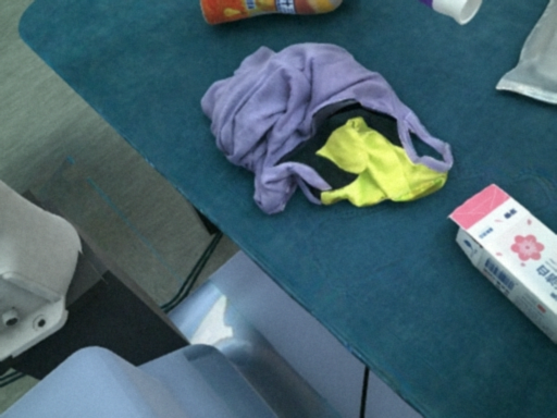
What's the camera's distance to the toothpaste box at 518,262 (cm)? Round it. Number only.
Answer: 45
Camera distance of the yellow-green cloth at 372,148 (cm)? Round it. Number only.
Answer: 55
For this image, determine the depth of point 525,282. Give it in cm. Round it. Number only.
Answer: 44
